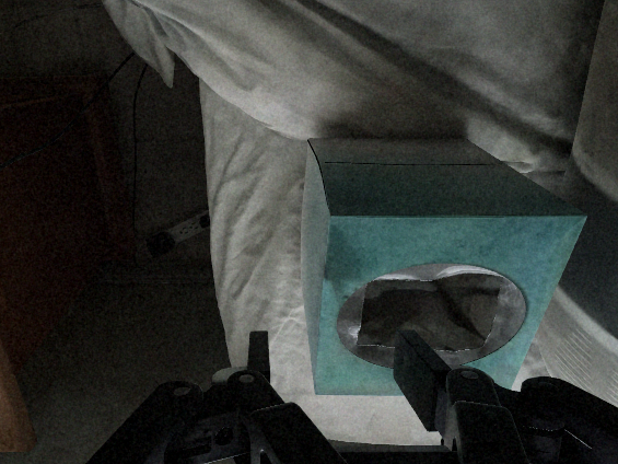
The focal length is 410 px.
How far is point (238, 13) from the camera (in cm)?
25.7
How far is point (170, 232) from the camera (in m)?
1.018
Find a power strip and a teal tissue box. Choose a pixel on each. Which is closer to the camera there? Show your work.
Power strip: pixel (197, 222), depth ≈ 100.7 cm
Teal tissue box: pixel (426, 215), depth ≈ 17.5 cm
Depths: 17.5 < 100.7
Closer to the camera: teal tissue box
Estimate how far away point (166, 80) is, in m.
0.484
